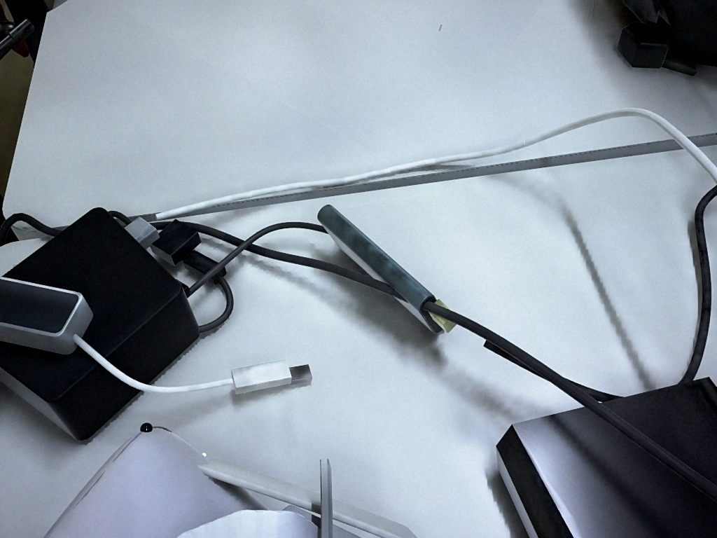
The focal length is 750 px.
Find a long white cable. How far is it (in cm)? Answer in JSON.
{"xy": [305, 183], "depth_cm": 58.0}
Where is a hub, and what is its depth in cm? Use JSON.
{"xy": [33, 312], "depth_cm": 43.9}
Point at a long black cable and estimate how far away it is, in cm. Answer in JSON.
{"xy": [381, 288], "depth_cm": 47.6}
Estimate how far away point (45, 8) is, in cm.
111.2
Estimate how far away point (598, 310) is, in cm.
50.3
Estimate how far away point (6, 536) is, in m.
0.433
